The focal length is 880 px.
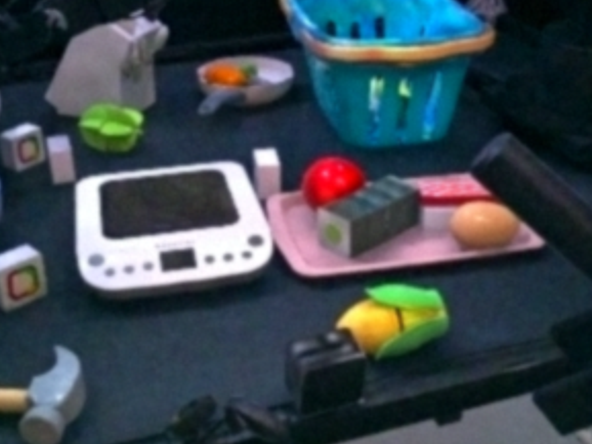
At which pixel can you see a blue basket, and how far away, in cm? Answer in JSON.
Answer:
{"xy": [351, 113], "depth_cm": 90.3}

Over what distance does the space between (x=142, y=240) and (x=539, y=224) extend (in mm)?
408

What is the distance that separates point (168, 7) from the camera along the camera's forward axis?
118.9 centimetres

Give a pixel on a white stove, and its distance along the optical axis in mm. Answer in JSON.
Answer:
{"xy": [166, 230], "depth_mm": 715}

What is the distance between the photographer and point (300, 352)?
0.542 metres

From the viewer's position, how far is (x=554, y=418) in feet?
1.263

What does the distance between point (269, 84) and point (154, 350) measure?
0.479 metres

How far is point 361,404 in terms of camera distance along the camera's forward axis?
57.7cm

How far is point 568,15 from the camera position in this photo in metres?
1.238

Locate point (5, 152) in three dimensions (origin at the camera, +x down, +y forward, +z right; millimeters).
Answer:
(-72, 898, -299)

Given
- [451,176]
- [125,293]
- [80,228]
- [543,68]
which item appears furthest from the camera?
[543,68]

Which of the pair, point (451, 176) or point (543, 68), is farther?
point (543, 68)

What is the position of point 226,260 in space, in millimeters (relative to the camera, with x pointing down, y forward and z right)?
(30, 686, -54)

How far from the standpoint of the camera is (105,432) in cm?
55.6

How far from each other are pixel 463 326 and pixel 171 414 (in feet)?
0.735

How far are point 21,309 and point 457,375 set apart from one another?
13.09 inches

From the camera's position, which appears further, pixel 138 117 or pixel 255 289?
pixel 138 117

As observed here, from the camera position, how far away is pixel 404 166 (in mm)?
896

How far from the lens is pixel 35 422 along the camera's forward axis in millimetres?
531
